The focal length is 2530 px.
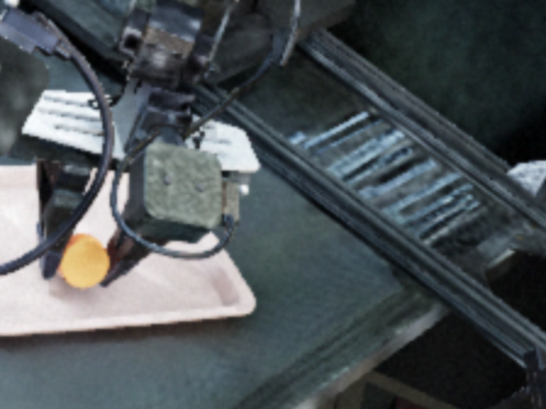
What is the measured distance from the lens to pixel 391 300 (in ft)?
5.585

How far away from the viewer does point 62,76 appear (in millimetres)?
1751

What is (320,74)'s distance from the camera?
1.913 metres

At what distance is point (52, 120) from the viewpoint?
145.3cm

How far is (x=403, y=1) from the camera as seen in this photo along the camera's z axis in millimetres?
1959

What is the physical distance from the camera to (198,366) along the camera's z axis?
155.0 cm

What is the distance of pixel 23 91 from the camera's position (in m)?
1.056

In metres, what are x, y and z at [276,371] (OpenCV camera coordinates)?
(0.002, 0.104, 1.579)

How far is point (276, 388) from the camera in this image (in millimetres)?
1567

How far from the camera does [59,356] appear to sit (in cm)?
149.9
